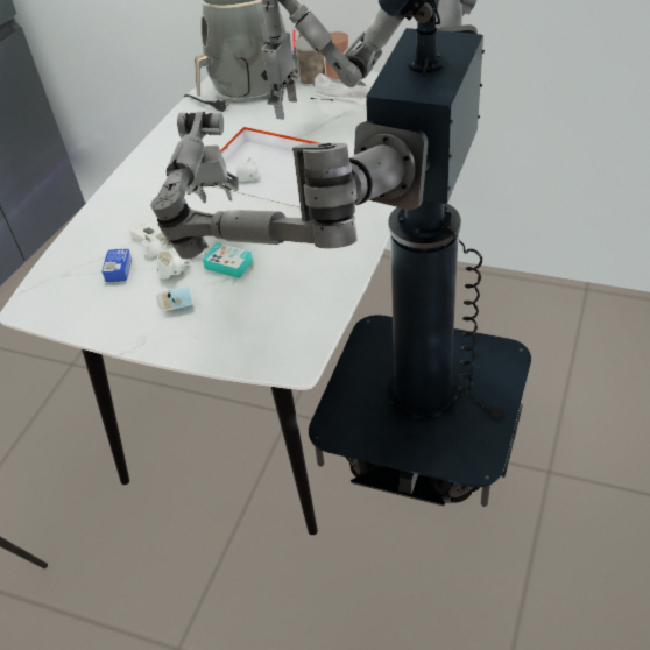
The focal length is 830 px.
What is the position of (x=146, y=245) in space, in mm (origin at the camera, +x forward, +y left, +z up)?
(2031, 434, 193)

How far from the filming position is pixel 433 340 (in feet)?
6.735

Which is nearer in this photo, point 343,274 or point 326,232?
point 326,232

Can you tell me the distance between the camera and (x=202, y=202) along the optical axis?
220.4cm

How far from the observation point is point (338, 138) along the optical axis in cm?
236.6

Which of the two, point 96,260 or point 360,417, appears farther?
point 360,417

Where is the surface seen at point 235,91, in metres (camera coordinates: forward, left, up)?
(2.517, 0.265, 0.694)

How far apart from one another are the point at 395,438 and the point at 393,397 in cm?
13.2

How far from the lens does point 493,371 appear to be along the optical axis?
2.337 metres

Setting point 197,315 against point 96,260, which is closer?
point 197,315

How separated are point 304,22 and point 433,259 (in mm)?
725

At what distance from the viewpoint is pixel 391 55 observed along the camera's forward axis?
5.444ft

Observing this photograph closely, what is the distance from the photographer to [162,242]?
209.6 cm

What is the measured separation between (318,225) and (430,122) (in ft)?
1.060

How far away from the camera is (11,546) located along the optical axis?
7.090 ft

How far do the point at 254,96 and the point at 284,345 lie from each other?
1.039 metres

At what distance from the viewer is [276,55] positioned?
7.064 feet
